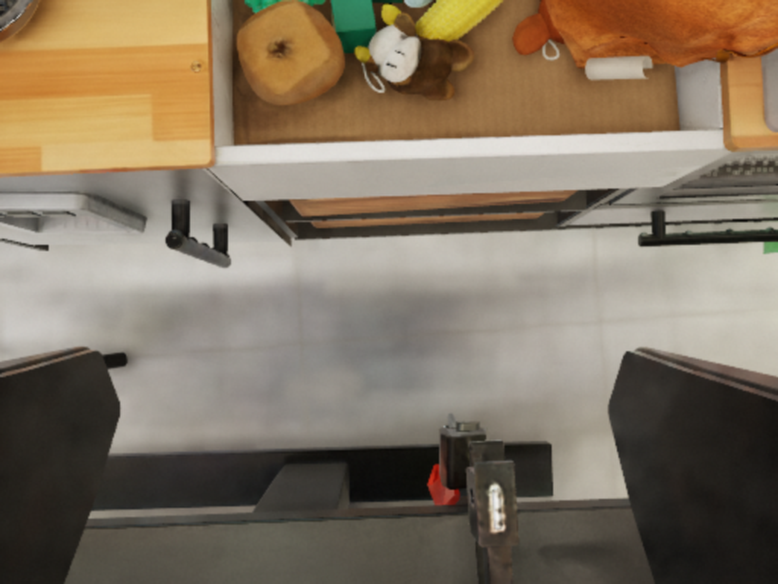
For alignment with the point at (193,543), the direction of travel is left.
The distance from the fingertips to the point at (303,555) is twenty-eight centimetres.
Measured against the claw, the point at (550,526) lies right.
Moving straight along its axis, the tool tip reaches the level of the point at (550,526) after twelve centimetres.
